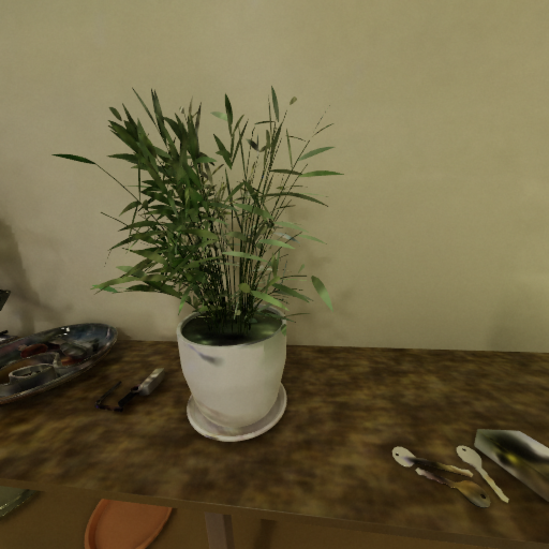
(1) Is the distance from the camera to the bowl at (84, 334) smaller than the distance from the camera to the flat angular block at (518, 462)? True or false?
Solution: false
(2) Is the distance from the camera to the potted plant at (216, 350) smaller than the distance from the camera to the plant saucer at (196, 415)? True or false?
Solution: true
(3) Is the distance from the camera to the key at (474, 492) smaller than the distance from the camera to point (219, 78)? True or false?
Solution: true
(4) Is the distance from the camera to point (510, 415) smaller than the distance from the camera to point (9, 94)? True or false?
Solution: true
